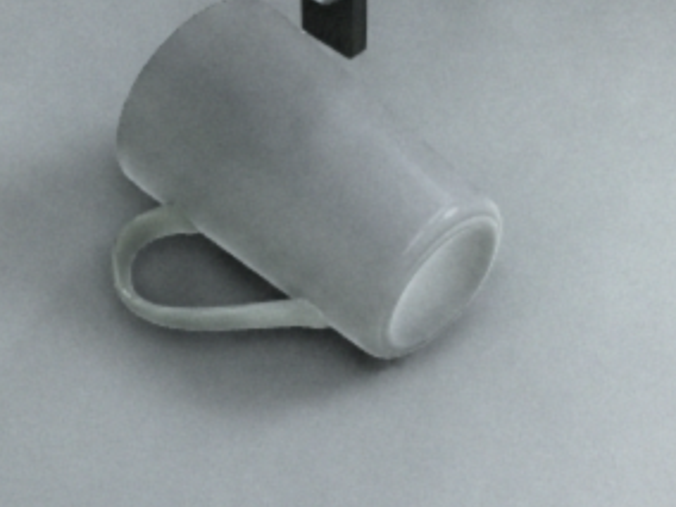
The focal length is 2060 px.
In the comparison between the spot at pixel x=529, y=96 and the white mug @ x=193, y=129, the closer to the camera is the white mug @ x=193, y=129.
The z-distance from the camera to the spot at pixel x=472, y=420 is 73.1 centimetres.
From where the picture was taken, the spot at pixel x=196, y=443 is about 71.9 centimetres away.
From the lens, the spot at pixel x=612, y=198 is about 81.1 centimetres away.
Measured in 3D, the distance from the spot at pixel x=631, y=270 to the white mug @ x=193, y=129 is 17.8 centimetres.
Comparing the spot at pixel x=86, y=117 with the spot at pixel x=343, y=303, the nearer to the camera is the spot at pixel x=343, y=303.
